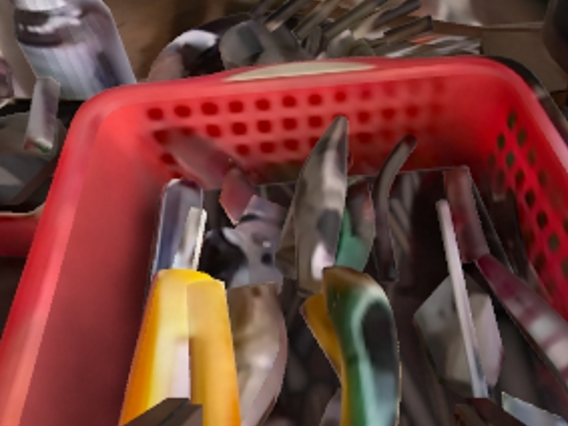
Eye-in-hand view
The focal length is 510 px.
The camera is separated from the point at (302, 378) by 7.6 in.
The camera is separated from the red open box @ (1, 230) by 9.9 in.
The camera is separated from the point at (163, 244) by 8.6 in.
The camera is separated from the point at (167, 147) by 10.2 in.
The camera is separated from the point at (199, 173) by 10.6 in.
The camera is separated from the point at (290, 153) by 10.4 in.
